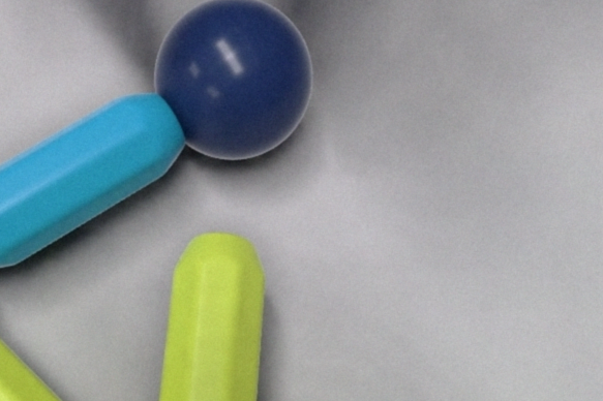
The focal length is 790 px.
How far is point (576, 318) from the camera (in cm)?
17.4
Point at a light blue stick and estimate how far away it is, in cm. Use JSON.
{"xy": [95, 160], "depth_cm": 15.9}
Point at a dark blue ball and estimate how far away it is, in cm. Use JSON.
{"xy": [213, 69], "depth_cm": 15.8}
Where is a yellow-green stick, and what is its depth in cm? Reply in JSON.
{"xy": [228, 338], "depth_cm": 14.6}
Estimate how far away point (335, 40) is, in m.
0.20
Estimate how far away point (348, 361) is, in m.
0.17
